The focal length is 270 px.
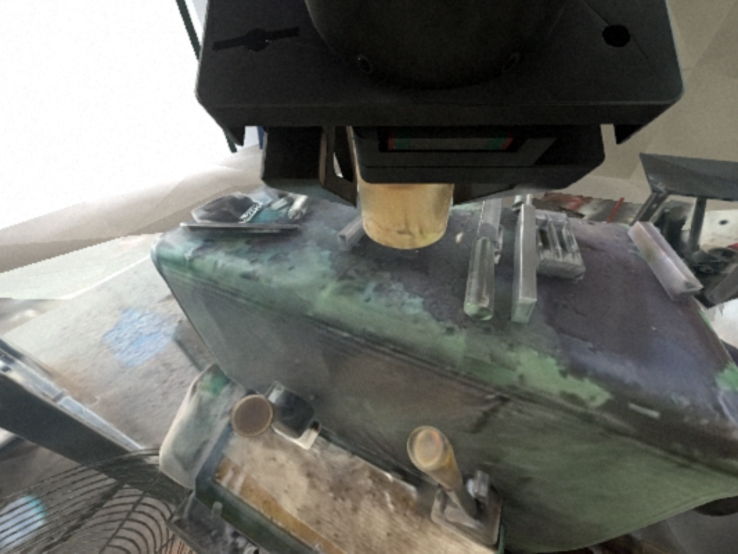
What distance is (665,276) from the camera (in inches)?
5.70

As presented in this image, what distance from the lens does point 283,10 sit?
0.196 ft

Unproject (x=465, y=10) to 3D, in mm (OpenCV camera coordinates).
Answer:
(15, -40, 39)

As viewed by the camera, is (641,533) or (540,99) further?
(641,533)

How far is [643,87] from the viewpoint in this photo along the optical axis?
49 millimetres

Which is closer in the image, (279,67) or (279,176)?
(279,67)

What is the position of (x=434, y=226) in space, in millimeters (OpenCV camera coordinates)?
(37, -28, 144)

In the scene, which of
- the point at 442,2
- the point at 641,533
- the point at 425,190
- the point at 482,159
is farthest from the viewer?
the point at 641,533

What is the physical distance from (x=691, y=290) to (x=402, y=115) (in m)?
0.186

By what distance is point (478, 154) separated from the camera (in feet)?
0.211

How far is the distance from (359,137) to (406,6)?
24 mm

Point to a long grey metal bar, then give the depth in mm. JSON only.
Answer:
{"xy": [481, 269], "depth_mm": 142}

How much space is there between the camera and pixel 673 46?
0.050 m

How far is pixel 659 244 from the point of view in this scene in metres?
0.158

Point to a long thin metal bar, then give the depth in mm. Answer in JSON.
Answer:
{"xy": [222, 227], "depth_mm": 214}

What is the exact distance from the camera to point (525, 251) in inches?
5.88

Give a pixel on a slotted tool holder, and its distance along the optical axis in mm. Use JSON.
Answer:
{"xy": [565, 265], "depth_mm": 143}

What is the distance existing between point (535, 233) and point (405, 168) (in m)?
0.134

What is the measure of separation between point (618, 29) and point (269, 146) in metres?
0.091

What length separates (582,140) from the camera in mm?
69
